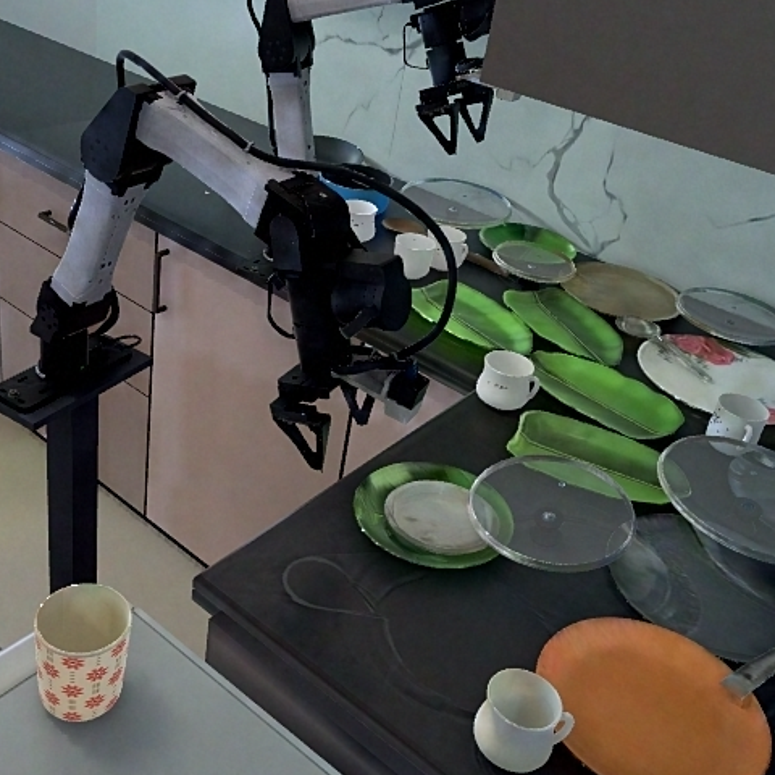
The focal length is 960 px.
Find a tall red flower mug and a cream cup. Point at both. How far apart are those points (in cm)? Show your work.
Tall red flower mug: pixel (76, 672), depth ≈ 79.8 cm
Cream cup: pixel (523, 709), depth ≈ 88.3 cm
Offset in the image plane ≈ 39.7 cm
Depth offset = 88.3 − 79.8 = 8.5 cm
Straight-line distance = √(offset in the image plane² + depth offset²) = √(39.7² + 8.5²) = 40.6 cm
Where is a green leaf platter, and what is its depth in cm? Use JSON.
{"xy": [557, 328], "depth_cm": 159.0}
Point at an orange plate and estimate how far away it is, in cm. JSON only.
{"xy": [624, 733], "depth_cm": 89.0}
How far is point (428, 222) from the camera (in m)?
0.956
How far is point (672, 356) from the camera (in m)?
1.553
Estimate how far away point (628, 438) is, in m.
1.296
